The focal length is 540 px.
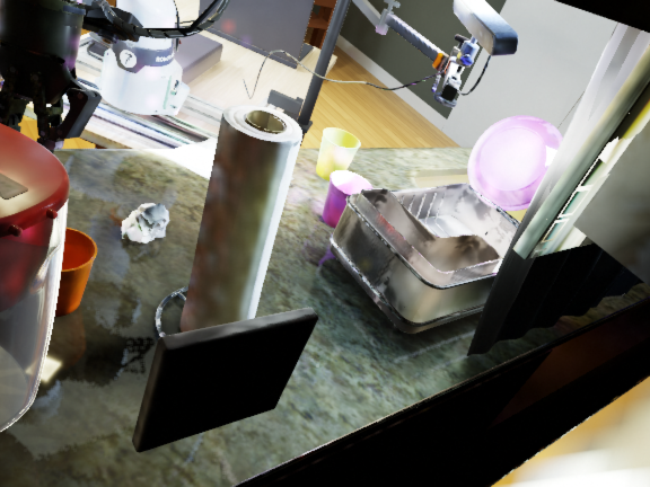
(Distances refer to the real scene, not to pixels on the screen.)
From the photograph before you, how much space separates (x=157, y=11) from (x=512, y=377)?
0.96 meters

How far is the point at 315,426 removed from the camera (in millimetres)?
635

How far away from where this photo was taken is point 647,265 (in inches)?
20.58

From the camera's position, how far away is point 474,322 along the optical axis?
89.2cm

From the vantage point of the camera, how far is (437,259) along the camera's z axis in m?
0.84

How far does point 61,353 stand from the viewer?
0.61 meters

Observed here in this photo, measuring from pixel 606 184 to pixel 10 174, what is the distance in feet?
1.75

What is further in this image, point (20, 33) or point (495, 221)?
point (495, 221)

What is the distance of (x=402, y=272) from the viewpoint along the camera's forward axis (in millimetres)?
764

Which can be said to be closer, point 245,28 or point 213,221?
point 213,221

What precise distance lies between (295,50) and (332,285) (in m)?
1.20

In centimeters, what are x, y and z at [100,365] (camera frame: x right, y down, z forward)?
(-24.5, 13.5, 61.1)

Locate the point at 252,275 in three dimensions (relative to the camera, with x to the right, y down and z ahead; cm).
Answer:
(-8.1, 3.6, 61.3)

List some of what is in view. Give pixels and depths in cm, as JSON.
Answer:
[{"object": "paper towel roll", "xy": [222, 286], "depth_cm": 61.0}, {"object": "yellow cup", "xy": [332, 155], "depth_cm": 106.5}, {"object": "metal container", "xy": [442, 267], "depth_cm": 86.3}]

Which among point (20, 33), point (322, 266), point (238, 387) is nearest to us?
point (238, 387)

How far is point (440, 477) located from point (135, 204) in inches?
33.78

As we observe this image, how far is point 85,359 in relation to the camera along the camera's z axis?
611 millimetres

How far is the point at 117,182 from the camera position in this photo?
2.882 feet
